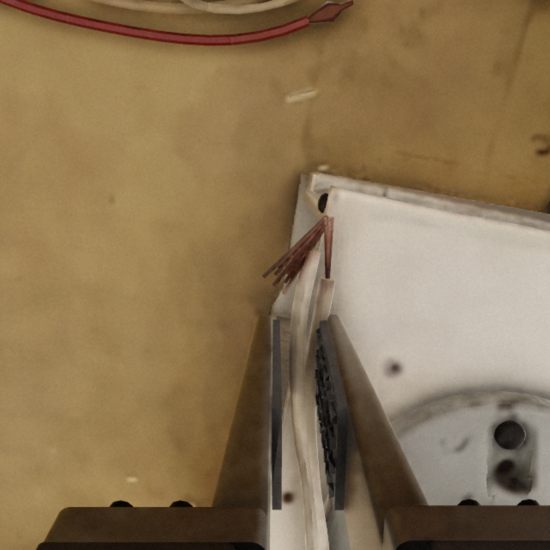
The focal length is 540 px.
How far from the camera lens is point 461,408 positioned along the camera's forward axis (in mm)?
167

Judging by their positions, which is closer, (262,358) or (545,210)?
(262,358)

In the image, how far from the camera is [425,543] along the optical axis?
6.5cm

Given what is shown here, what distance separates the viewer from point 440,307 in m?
0.17

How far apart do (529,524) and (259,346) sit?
0.246ft

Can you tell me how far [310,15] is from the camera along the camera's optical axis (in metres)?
0.24

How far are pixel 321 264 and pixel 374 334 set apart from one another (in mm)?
29

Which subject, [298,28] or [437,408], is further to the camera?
[298,28]

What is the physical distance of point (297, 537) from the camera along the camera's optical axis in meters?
0.18

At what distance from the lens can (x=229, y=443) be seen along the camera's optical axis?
0.09 m

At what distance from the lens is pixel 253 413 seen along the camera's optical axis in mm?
102

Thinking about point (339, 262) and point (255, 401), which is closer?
point (255, 401)

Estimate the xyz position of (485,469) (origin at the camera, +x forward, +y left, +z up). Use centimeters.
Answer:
(16.5, -6.5, -6.0)

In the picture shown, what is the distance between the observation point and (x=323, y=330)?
0.471ft

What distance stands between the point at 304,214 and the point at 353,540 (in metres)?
0.19

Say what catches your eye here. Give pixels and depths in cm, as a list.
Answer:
- white looped cable (218, 9): 23.9 cm
- white wire (313, 504): 16.2 cm

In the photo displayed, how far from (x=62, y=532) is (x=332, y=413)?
5.7 centimetres

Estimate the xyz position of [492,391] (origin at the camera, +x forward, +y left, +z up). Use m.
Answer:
(0.176, -0.071, -0.038)
